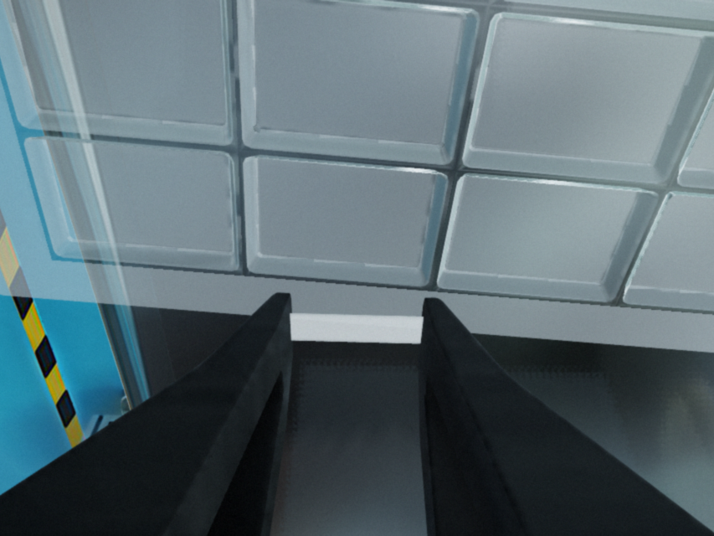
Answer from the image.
Checking: how far is point [0, 502] from the thin white strip located at [312, 323]?

6.6 cm

Could you work out the distance between point [29, 456] and point [46, 499]?

168.3 cm

How far into the scene is point [233, 366], counting from the camera?

8.1 cm

Camera-to-point [29, 456] range?

149.2 cm

